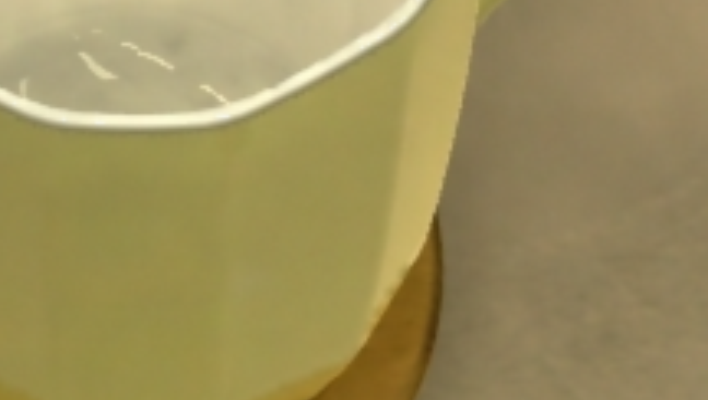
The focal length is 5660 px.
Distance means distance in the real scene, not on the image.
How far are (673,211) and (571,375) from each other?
29mm

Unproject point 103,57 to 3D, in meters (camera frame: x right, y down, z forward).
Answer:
(-0.033, -0.019, 0.750)

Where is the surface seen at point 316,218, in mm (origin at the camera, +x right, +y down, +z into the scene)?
(-4, 2, 662)

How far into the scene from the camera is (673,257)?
757mm

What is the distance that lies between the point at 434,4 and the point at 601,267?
0.122 m

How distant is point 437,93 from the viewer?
0.665 m

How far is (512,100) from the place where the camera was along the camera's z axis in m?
0.767

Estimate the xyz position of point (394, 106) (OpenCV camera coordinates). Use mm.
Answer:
(5, -11, 649)

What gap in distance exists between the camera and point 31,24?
29.30 inches

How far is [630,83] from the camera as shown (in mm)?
769

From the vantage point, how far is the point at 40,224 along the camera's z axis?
0.648 m

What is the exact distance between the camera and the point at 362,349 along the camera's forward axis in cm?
74.0

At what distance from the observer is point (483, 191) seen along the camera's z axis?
2.495ft

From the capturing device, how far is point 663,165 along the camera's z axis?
2.504ft

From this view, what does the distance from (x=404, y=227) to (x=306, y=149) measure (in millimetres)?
48
